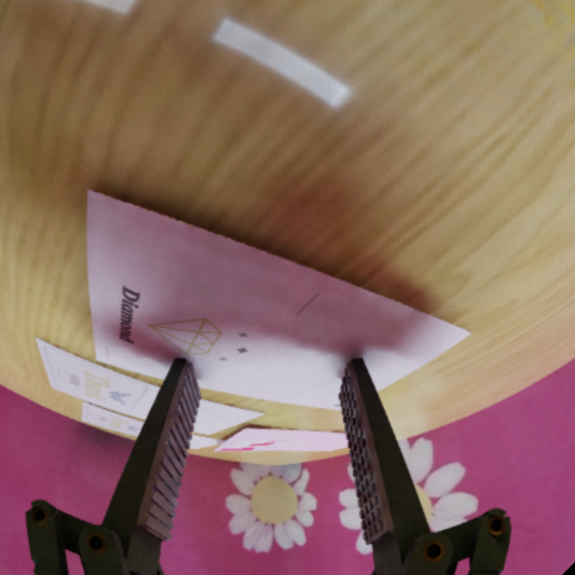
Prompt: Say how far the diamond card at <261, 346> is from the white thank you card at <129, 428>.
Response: 0.235 metres

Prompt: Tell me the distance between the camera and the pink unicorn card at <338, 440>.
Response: 0.243 metres

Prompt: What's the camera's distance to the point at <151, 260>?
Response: 0.065 metres

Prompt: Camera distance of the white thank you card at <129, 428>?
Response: 0.232 metres

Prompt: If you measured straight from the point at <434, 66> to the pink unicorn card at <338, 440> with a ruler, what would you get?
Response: 0.280 metres

